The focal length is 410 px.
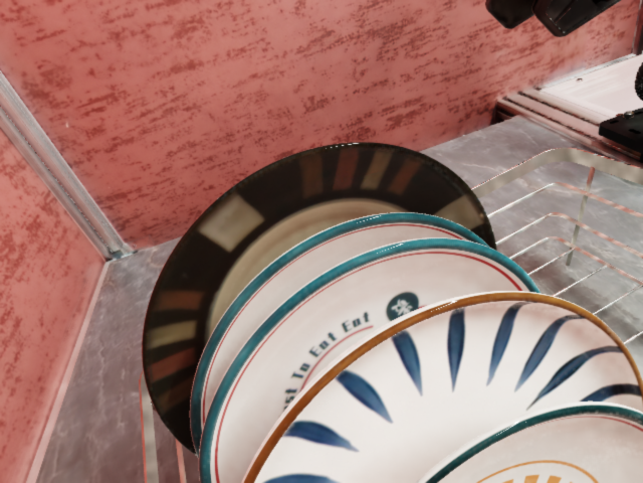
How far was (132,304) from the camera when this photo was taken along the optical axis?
1.780 feet

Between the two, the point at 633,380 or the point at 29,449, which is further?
the point at 29,449

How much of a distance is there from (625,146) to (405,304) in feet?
1.553

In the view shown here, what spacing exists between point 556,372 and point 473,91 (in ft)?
2.084

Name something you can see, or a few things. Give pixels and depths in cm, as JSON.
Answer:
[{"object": "wire dish rack", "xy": [586, 158], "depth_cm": 34.8}]

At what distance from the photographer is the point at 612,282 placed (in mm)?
373

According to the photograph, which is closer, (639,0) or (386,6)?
(386,6)

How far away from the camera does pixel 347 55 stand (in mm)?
626

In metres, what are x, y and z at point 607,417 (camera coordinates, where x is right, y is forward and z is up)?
(0.102, 0.144, -0.062)

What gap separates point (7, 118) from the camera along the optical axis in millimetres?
546

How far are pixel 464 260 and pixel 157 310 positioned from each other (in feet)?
0.491

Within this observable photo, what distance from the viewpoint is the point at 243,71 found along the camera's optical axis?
1.991 ft

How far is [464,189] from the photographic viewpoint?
0.235 m

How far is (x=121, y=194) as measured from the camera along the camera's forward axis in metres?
0.671

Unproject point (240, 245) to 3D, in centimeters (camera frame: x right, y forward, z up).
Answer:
(-4.2, 20.9, -0.2)

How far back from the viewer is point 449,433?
17.2 centimetres

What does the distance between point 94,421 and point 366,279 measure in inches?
14.59

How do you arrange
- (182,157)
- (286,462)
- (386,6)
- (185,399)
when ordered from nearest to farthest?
(286,462) → (185,399) → (386,6) → (182,157)
